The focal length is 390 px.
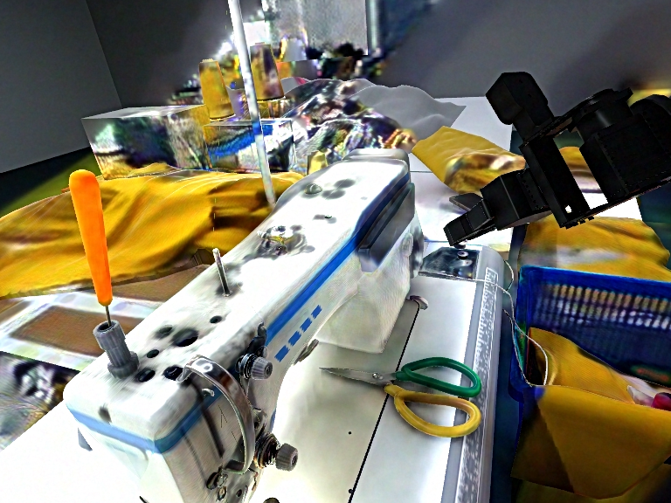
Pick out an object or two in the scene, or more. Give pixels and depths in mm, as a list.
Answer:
- thread stand (244, 51): 709 mm
- white sewing machine (197, 418): 241 mm
- orange tapered rod (93, 235): 190 mm

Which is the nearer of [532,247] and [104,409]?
[104,409]

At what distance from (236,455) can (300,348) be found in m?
0.097

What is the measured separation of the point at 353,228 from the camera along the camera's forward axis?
16.07 inches

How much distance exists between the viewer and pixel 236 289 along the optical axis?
1.025 feet

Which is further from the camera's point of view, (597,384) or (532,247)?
(532,247)

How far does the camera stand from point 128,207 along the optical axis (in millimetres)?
961

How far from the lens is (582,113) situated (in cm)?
34.5

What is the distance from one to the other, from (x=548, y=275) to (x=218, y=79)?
3.850 ft

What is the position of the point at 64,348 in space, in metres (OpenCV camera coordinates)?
(-0.440, 0.158, 0.634)

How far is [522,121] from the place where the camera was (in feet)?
1.334

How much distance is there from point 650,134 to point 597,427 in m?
0.466

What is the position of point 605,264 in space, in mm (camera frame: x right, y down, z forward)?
(740, 35, 1073)

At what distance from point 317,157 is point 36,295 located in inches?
27.32

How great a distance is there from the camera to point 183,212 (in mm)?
865

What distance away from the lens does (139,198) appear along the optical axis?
0.963 meters

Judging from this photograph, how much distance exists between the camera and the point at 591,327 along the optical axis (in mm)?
952

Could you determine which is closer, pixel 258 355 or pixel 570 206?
pixel 258 355
